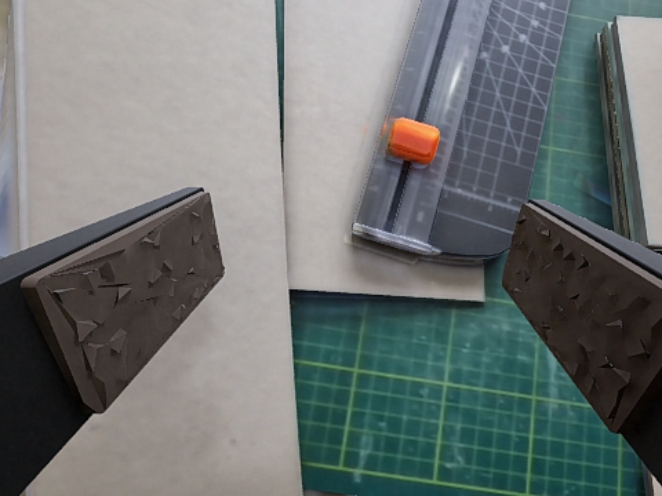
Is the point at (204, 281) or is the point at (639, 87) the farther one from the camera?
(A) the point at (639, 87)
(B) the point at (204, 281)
A

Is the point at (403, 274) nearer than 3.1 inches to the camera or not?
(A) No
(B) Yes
A

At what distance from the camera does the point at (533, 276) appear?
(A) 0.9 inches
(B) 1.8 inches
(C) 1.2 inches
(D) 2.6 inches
D

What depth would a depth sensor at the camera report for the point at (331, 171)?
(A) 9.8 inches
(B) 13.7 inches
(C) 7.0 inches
C

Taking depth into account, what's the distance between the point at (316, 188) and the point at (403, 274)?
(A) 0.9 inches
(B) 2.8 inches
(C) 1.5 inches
B

